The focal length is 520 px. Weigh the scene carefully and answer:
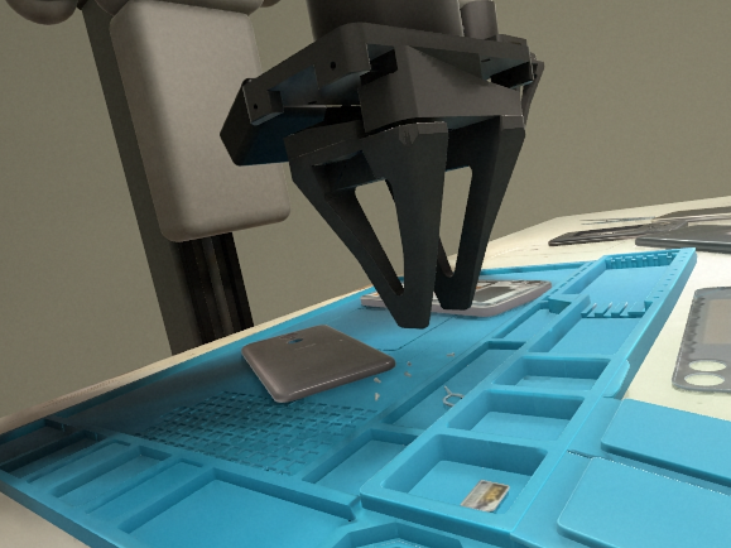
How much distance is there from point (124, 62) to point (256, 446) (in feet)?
1.923

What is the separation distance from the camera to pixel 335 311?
0.492m

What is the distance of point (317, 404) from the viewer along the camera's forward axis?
0.259 metres

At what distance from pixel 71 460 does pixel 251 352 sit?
0.143 m

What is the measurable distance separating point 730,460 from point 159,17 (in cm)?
68.2

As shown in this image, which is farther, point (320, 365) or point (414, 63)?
point (320, 365)

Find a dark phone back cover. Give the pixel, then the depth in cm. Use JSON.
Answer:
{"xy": [311, 374], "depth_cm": 29.0}

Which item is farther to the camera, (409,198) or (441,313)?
(441,313)

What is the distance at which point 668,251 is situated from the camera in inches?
16.66

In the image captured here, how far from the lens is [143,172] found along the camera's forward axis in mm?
751

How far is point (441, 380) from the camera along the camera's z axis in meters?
0.251

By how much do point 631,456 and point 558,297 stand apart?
7.93 inches

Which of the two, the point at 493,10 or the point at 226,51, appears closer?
the point at 493,10

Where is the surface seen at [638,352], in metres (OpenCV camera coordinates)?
(0.124, 0.036, 0.231)

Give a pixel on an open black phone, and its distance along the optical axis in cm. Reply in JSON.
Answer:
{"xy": [647, 230], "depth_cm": 58.1}

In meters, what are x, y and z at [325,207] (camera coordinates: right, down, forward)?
(-0.016, -0.026, 0.205)

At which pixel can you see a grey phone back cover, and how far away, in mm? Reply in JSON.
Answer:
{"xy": [719, 318], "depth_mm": 271}

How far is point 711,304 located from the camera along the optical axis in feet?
0.971

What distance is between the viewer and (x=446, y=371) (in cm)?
25.6

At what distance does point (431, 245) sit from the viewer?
18.5cm
